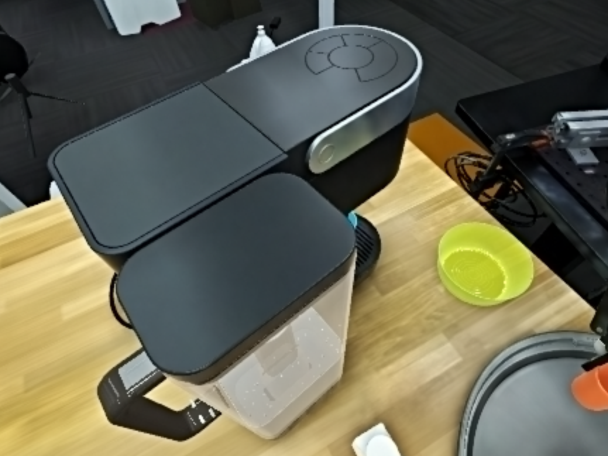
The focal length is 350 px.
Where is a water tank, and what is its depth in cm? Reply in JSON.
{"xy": [263, 380], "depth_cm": 21.3}
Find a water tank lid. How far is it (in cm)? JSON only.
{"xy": [182, 304], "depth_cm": 16.9}
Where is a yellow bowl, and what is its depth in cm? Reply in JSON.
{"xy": [477, 259], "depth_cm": 51.8}
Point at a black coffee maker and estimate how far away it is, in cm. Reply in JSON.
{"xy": [182, 141], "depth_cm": 23.9}
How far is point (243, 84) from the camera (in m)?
0.276
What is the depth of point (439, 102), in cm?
192.8
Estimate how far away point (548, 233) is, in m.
0.727
